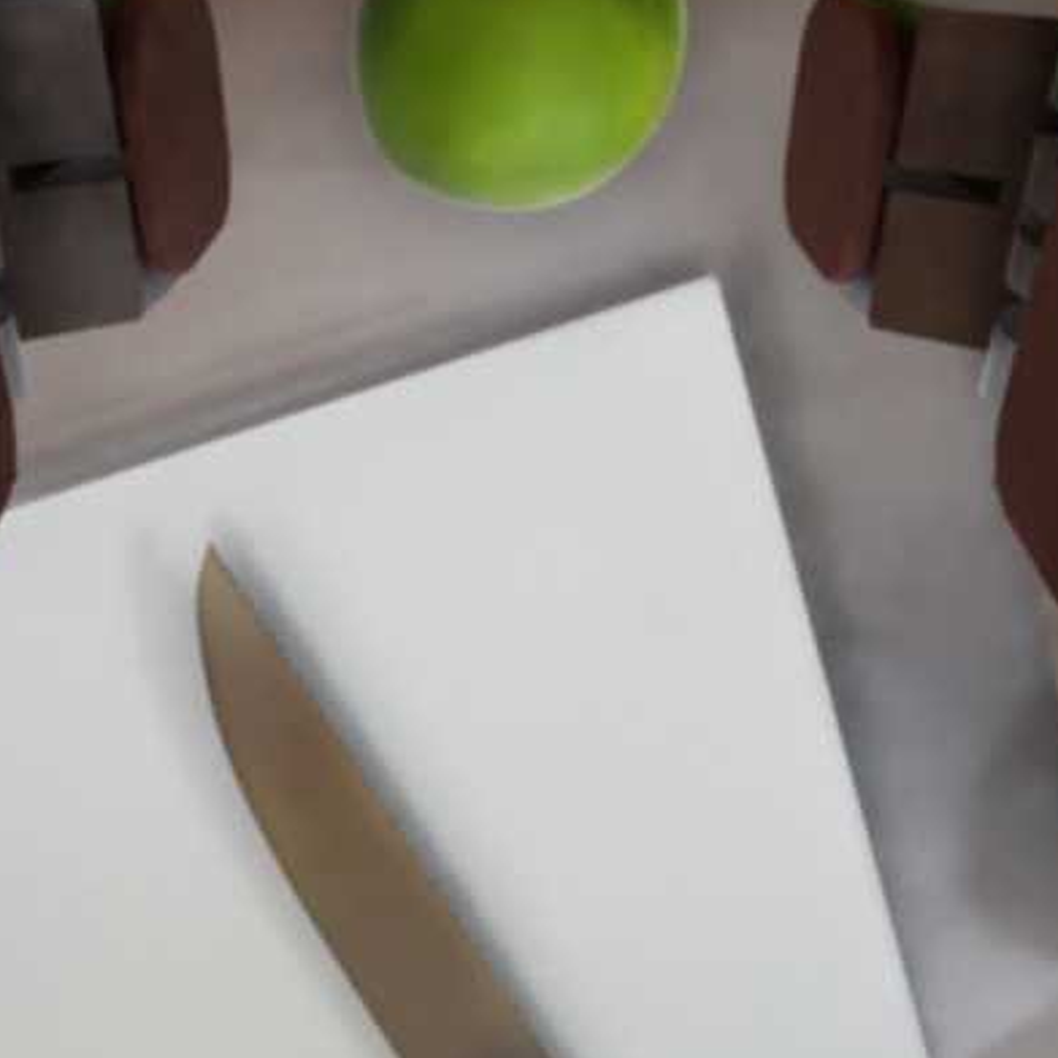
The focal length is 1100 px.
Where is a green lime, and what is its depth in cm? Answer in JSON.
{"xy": [575, 66], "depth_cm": 15.2}
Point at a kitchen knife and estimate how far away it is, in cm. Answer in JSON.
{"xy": [353, 899], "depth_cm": 24.3}
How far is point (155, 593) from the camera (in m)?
0.231
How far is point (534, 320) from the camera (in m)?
0.221
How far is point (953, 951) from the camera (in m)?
0.270
